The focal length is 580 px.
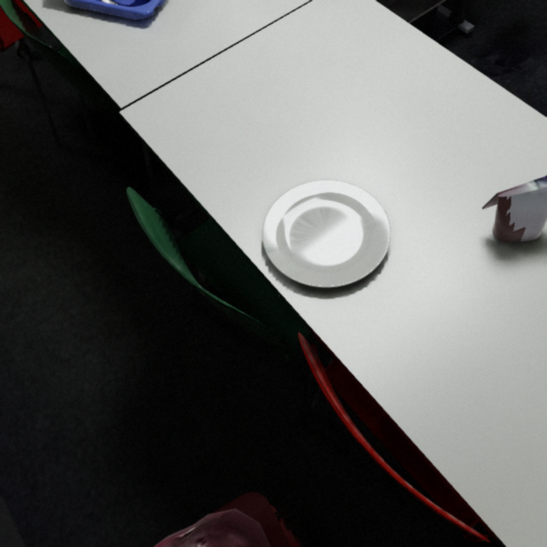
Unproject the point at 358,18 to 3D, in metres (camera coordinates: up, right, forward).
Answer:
(0.676, 0.225, 1.527)

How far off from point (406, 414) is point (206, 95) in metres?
0.90

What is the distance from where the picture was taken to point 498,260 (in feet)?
3.76

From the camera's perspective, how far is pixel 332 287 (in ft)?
3.75

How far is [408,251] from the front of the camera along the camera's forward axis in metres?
1.17

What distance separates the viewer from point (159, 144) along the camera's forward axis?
1.37 meters

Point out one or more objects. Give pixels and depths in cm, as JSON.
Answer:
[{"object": "white plate", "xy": [338, 244], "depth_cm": 118.2}]

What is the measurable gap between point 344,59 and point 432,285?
665 millimetres

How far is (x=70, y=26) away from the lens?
1603mm

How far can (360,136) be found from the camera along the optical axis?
132.9 centimetres

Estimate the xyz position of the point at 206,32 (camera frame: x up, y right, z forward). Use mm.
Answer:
(649, -180, 1548)

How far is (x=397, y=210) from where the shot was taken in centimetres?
122.1

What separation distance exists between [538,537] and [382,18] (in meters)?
1.26

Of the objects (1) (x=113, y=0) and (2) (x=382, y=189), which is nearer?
(2) (x=382, y=189)

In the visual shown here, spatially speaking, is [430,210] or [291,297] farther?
[430,210]

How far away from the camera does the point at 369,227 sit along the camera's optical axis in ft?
3.91

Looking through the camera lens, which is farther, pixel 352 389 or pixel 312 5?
pixel 312 5

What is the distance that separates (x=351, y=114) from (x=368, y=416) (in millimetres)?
703
